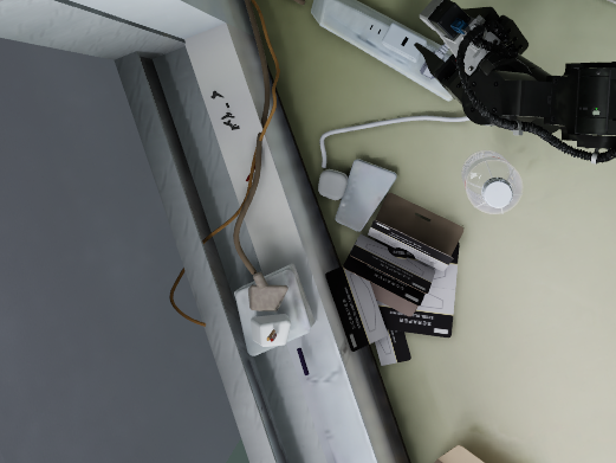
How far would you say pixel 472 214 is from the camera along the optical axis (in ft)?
3.923

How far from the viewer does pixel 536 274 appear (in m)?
1.195

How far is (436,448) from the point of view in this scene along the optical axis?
124.5 cm

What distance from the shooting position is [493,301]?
1.207 metres

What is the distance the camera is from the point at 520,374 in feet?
3.988

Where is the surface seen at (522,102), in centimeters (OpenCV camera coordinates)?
(20.6, -12.9, 84.7)

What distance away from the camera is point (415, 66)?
115.0 cm

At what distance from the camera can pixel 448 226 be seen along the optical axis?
1.198m

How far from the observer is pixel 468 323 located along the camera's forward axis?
3.989ft

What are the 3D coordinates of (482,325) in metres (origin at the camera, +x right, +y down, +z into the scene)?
(0.235, 0.125, 1.214)

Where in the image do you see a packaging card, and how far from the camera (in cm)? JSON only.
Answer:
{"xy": [358, 316], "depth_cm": 119.6}
